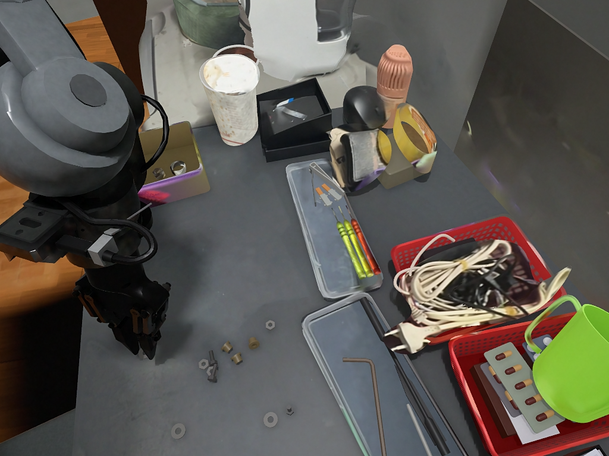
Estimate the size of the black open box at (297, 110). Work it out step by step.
True size ≈ 12.5 cm
Opposite edges: (258, 119), (328, 104)
Apparent size = √((328 - 258)² + (119 - 104)²) = 72 px
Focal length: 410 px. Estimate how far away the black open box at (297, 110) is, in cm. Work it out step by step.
Depth = focal length × true size / apparent size = 410 × 12.5 / 72 = 71.2 cm
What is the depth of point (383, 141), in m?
0.66
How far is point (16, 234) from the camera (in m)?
0.28
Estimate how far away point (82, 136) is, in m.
0.26
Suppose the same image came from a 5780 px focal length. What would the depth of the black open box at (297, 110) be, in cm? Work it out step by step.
Depth = focal length × true size / apparent size = 5780 × 12.5 / 72 = 1003.5 cm
